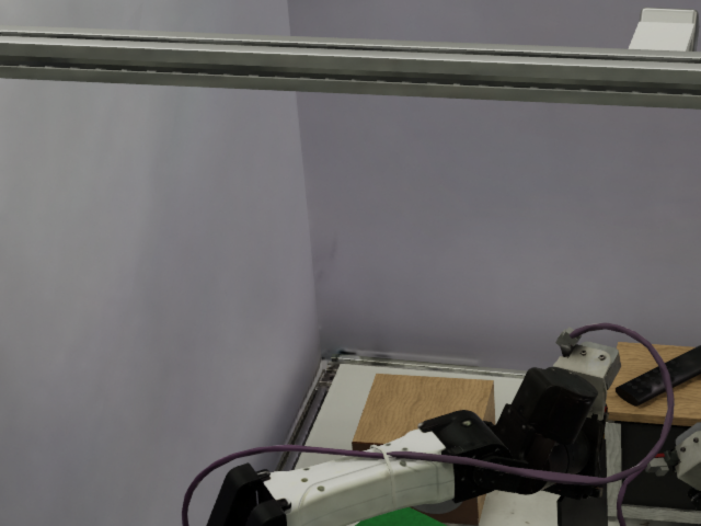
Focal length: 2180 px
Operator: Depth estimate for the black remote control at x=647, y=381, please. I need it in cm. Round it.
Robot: Roughly 259 centimetres from the viewpoint.
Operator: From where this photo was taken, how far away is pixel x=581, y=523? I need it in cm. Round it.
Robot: Roughly 233 centimetres.
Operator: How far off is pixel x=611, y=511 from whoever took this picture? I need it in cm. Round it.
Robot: Roughly 264 centimetres from the viewpoint.
